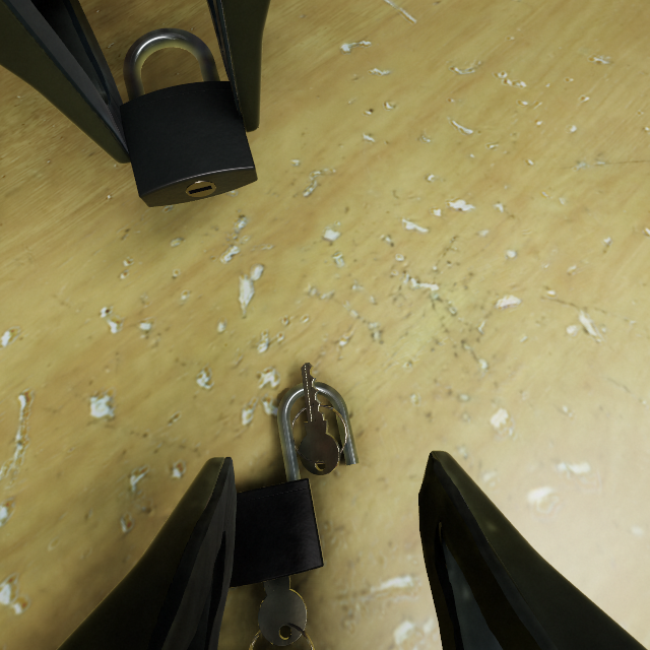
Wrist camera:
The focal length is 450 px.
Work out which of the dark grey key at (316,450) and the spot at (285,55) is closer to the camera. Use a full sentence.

Of the dark grey key at (316,450) and the spot at (285,55), the lower depth value goes to the dark grey key at (316,450).

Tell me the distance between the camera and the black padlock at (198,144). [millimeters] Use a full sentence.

The black padlock at (198,144) is at a depth of 120 mm.

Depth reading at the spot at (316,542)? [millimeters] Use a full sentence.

The range from the camera to the spot at (316,542) is 147 mm.

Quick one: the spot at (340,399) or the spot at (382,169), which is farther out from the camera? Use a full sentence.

Of the spot at (382,169) and the spot at (340,399), the more distant from the viewpoint is the spot at (382,169).

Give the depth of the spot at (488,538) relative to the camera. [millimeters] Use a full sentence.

From the lens, the spot at (488,538) is about 73 mm away.

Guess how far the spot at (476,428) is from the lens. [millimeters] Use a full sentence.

The estimated depth of the spot at (476,428) from the camera is 169 mm.

